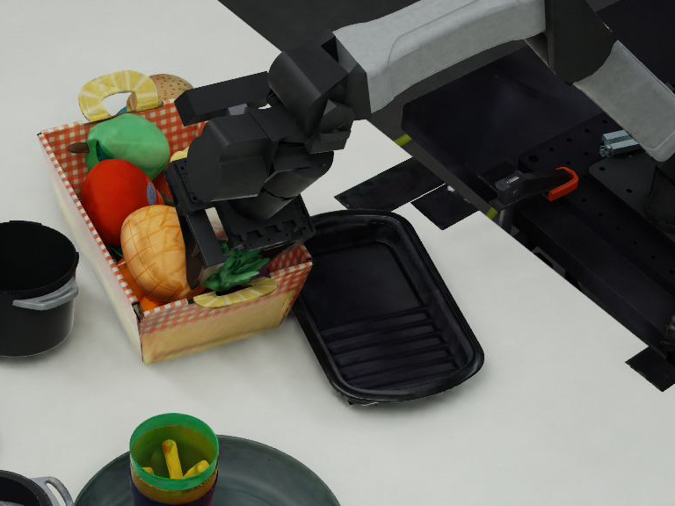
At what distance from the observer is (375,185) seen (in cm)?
286.2

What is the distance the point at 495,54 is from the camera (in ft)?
13.919

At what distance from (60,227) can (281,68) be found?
43.8 centimetres

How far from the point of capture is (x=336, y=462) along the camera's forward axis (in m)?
2.584

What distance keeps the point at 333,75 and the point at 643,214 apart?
0.531 m

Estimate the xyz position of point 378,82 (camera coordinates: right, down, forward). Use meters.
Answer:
(0.035, -0.146, 2.424)

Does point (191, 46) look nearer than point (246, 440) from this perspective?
No

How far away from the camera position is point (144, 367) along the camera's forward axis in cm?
265.3

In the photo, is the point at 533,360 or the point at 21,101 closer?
the point at 533,360

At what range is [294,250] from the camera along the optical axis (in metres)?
2.651

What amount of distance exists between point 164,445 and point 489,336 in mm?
409

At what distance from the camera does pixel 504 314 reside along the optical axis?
274.1 centimetres

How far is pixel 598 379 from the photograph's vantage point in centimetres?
268.8

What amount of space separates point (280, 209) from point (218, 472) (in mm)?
244

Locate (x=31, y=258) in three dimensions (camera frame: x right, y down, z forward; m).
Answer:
(-0.291, 0.005, 2.689)

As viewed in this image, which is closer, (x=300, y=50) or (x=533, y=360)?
(x=300, y=50)

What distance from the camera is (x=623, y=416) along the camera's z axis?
265.4 cm
